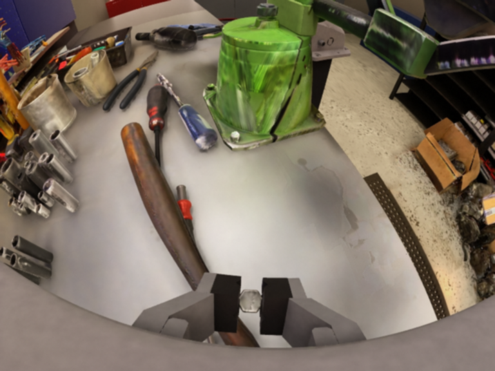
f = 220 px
From the fingertips, the distance to the metal socket @ (62, 174) comes to 30.6 centimetres.
For the fingertips to be even with the brown handled ball peen hammer @ (148, 175), the arm must advance 12.7 centimetres.
To bring the fingertips to the green machine, the gripper must move 1.7 centimetres right, 15.7 centimetres up and 14.6 centimetres forward.
With respect to the gripper tips, the lateral displacement of the brown handled ball peen hammer @ (148, 175) is 10.9 centimetres left.
